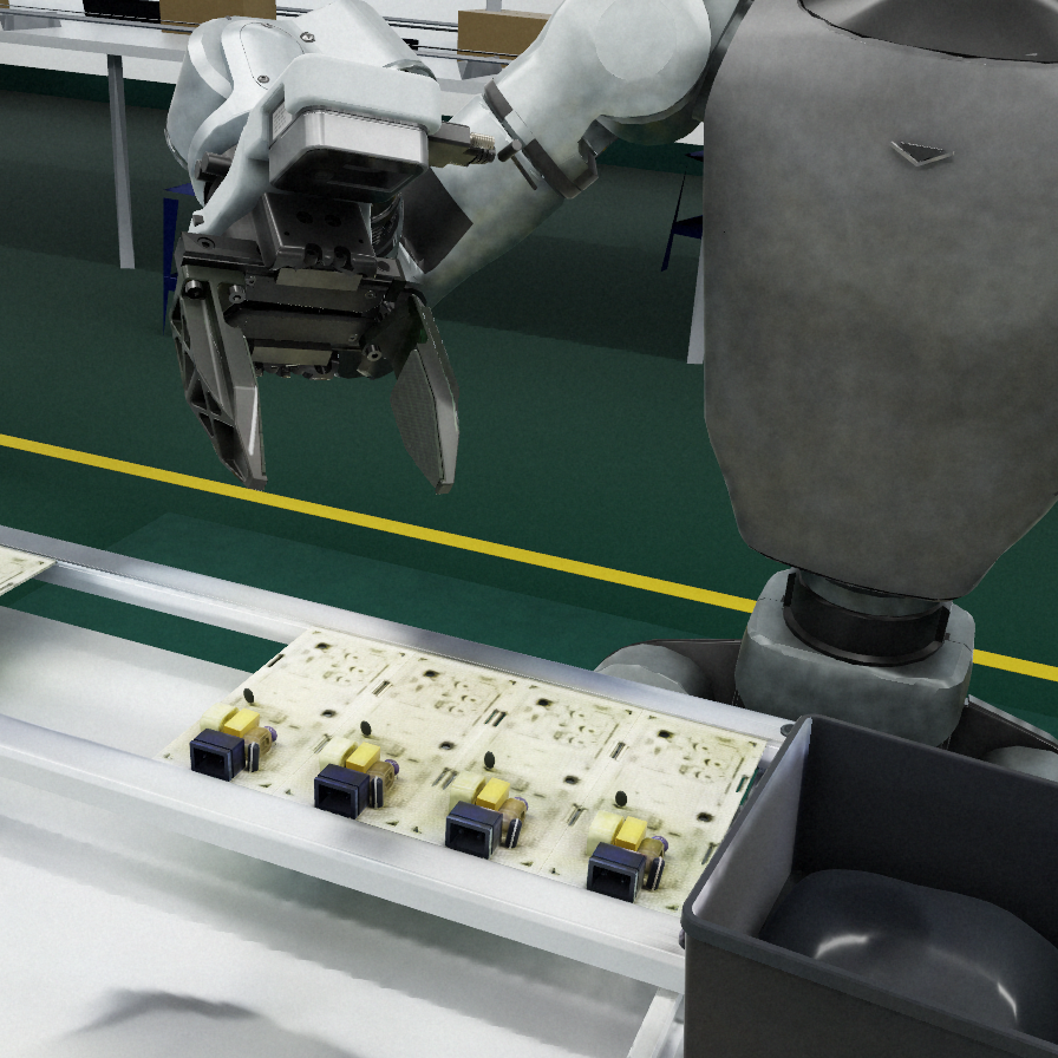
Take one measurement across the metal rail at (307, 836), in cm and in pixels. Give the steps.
Physical span: about 2.8 cm
Opposite edges: (296, 871), (316, 809)
Span in the image = sqrt((316 - 296)^2 + (871 - 809)^2) = 65 px
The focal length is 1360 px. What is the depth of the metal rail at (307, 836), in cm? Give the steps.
Depth = focal length * physical span / span in the image = 1360 * 2.8 / 65 = 58.6 cm
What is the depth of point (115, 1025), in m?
0.567
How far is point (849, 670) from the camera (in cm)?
77.5
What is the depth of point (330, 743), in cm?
62.4
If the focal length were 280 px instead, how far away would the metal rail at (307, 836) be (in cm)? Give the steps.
Depth = focal length * physical span / span in the image = 280 * 2.8 / 65 = 12.1 cm
